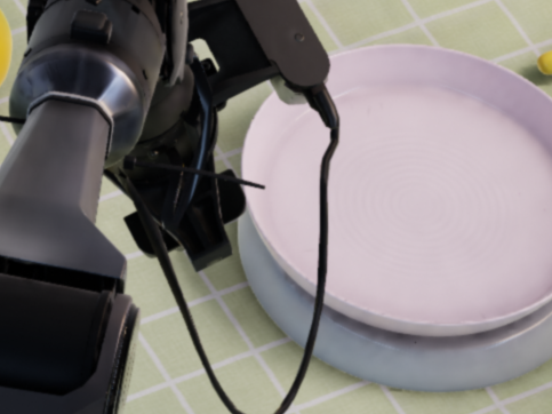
- depth check: the spot at pixel (215, 41) beyond the spot at pixel (346, 31)? True or false?
- False
- Depth reading at the spot at pixel (121, 248)? Tell me briefly.
- Close to 2.16m.
- Depth to the spot at pixel (501, 367), please. Tell me briefly.
- About 2.12m from the camera.
- How far back from the lens is the spot at pixel (385, 244)? Tell me briefly.
- The depth is 2.15m.
- How far away from the viewer does the spot at pixel (429, 149) sit? Tell me briefly.
- Maybe 2.19m.
